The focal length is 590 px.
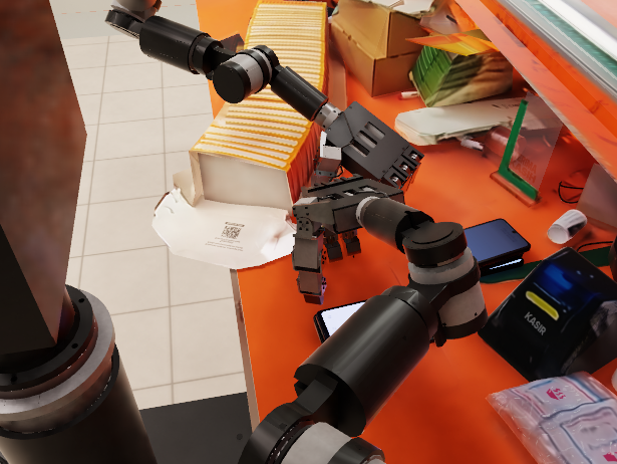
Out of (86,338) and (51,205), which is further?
(86,338)

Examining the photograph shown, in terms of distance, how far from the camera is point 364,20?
1.346m

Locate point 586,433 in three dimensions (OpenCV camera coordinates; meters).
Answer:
(0.325, 0.235, 0.688)

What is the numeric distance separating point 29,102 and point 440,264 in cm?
38.5

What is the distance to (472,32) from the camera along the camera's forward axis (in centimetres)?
122.1

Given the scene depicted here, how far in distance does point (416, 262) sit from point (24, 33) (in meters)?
0.395

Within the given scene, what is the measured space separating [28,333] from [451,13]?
1129 mm

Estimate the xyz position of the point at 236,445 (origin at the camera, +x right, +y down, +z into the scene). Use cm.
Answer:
(-14.3, 42.3, 117.0)

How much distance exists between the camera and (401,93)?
136.9cm

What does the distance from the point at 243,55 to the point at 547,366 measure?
2.121 ft

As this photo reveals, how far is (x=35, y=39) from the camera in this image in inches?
18.68

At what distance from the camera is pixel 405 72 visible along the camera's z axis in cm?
137.2

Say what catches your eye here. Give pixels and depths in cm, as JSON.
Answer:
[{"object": "black kasir box", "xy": [545, 318], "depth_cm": 78.8}, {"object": "clear acrylic sign", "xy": [528, 126], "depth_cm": 104.9}, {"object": "white open paper box", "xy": [231, 241], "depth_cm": 100.4}, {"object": "orange folded sheet", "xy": [471, 43], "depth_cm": 116.0}]

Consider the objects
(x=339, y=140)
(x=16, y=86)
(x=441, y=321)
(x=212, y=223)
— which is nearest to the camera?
(x=16, y=86)

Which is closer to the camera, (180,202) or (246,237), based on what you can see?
(246,237)

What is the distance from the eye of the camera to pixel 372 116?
993mm

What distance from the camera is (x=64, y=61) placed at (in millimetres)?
569

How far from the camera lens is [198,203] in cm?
107.6
